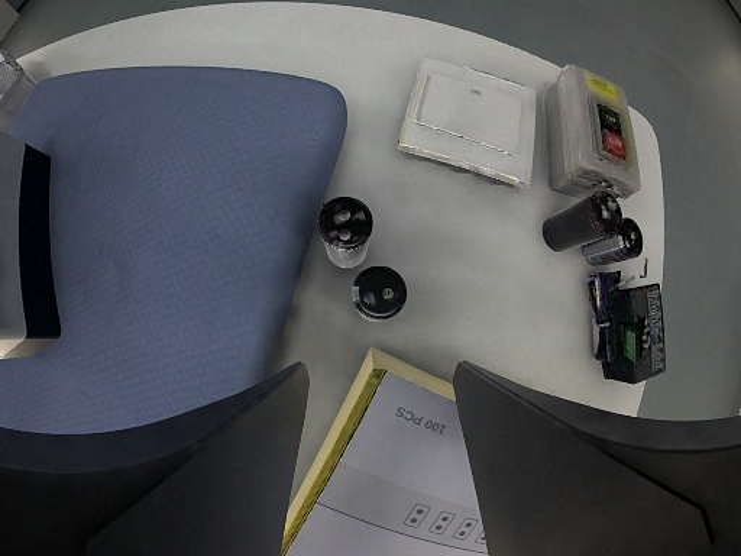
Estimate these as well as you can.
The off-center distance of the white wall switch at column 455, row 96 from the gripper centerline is 2.2 in right.
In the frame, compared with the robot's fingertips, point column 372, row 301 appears higher.
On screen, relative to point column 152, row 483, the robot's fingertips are higher.
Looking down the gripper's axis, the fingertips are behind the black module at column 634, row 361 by 1.1 in.
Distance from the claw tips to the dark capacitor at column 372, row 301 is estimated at 2.2 in.
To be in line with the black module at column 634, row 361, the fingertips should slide 6.9 in right.
